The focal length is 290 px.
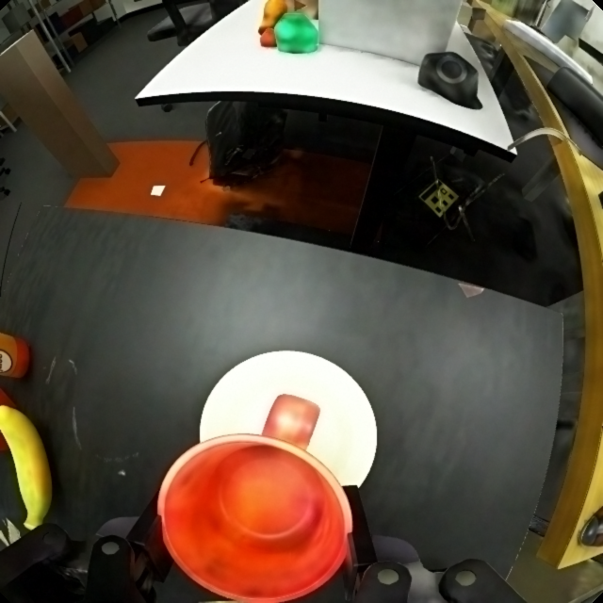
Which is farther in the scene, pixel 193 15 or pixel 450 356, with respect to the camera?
pixel 193 15

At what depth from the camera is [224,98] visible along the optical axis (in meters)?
0.392

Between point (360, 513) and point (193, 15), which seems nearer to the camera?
point (360, 513)

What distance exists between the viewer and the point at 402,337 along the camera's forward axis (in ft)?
0.536

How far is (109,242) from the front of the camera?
0.614 feet

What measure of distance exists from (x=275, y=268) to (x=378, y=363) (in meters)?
0.084

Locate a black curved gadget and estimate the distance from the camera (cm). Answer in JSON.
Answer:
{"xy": [453, 70], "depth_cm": 31.4}

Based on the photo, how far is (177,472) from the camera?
70 millimetres

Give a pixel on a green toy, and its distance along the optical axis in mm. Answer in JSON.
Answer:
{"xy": [304, 35], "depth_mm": 373}

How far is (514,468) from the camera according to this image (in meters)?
0.134

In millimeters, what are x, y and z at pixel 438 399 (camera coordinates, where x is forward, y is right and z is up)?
(152, 82, -59)

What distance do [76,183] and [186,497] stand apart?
1791 millimetres

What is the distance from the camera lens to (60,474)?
0.442ft

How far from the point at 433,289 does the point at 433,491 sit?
0.128 metres

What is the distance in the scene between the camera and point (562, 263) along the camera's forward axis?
3.244ft

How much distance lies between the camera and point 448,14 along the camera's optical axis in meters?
0.271

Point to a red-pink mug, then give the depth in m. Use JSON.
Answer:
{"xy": [231, 529], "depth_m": 0.091}

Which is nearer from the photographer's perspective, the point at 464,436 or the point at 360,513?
the point at 360,513

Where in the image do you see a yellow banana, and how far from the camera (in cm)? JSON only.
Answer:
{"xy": [37, 480], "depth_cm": 11.3}

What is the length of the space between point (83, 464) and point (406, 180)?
129.9cm

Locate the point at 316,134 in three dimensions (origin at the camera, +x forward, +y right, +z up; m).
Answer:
(1.186, 0.068, 0.777)

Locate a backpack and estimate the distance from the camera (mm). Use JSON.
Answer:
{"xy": [234, 135], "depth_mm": 937}
